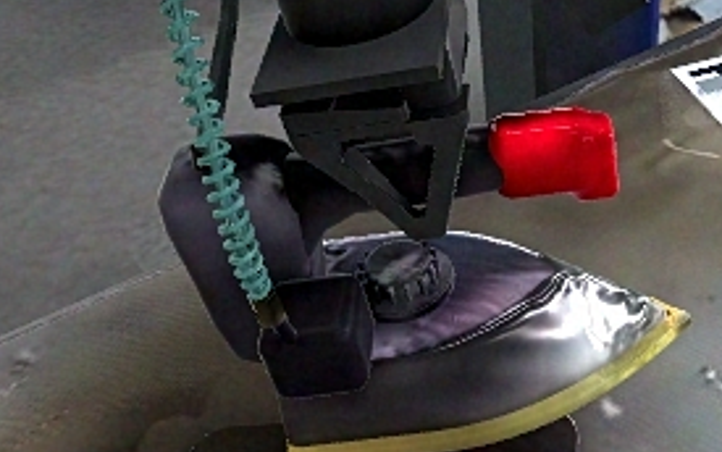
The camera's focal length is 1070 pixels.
<question>Is the point at x=707, y=377 further back in the scene than the point at x=114, y=211?</question>
<answer>no</answer>
<question>Is the point at x=98, y=206 further back in the scene than the point at x=326, y=340?</question>
<answer>yes</answer>
<question>Is the point at x=649, y=24 further back in the scene than the point at x=384, y=27?</question>
<answer>yes</answer>
<question>How far from the camera would you say the point at x=676, y=3 is?</question>
<answer>About 223 centimeters from the camera.</answer>
<question>How far are the point at x=98, y=206 and the point at x=326, y=340 from each other?</question>
<answer>Approximately 180 centimeters.</answer>
